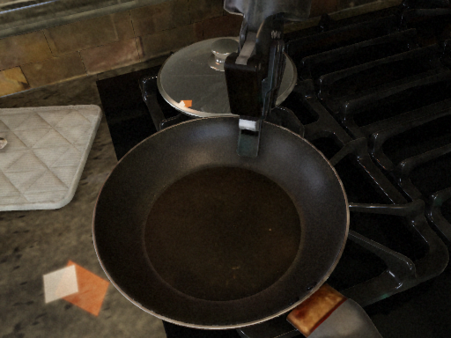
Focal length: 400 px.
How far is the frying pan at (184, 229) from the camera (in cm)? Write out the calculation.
True span ≈ 20.2 cm
Edges: (93, 213), (347, 232)
Apparent span = sqrt((347 - 93)^2 + (232 - 213)^2) = 255 px
Distance = focal length * true span / apparent span = 400 * 20.2 / 255 = 31.7 cm
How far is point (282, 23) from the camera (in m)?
0.36
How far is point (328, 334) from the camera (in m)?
0.25
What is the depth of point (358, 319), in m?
0.25
